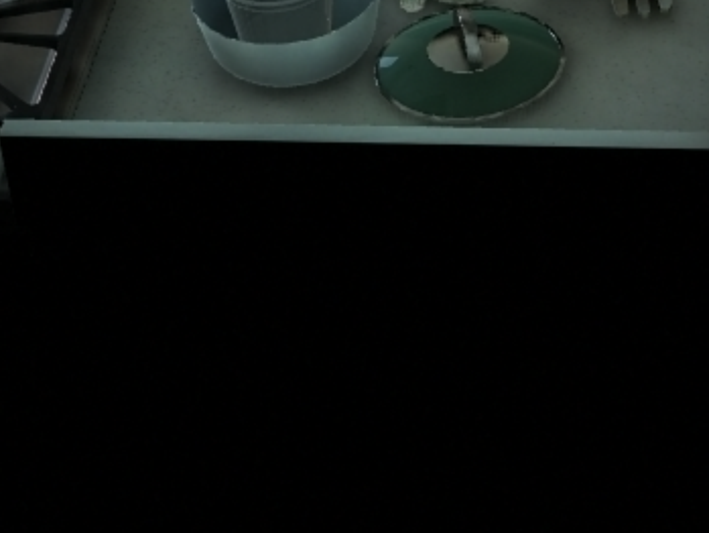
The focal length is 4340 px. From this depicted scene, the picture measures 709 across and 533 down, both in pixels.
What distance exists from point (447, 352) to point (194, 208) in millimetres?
266

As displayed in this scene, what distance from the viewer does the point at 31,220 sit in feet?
12.607

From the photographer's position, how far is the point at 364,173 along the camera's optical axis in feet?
12.285

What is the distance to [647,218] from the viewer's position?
12.216 feet

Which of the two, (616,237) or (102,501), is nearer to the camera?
(616,237)

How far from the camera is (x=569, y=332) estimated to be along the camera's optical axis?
3.829 meters

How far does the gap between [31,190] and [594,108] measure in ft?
1.674

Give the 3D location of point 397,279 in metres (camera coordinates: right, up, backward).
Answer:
(0.038, -0.012, -3.824)

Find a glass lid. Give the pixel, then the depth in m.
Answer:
[431, 76], 3.922 m

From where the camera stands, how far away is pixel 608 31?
398.2 centimetres

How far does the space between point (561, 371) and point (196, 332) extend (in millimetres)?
331

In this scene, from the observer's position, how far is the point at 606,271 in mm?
3778

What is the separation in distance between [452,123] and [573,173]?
0.222m

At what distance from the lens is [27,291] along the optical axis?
12.919 feet

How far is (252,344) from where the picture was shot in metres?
3.902

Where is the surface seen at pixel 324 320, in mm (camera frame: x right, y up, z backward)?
(-27, -48, -3869)
